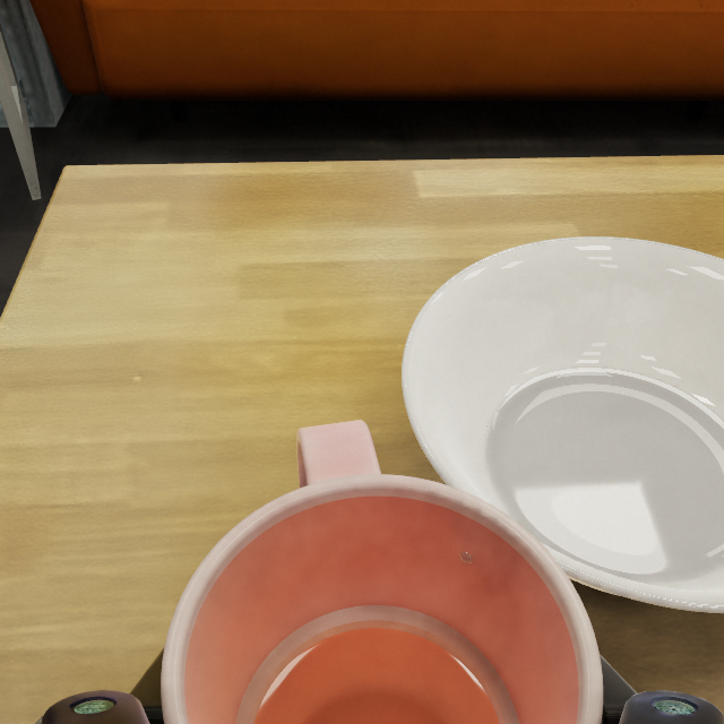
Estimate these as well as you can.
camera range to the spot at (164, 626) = 242 millimeters.
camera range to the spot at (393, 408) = 307 millimeters.
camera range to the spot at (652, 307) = 308 millimeters.
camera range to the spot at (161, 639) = 238 millimeters.
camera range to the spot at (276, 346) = 332 millimeters.
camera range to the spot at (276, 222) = 398 millimeters.
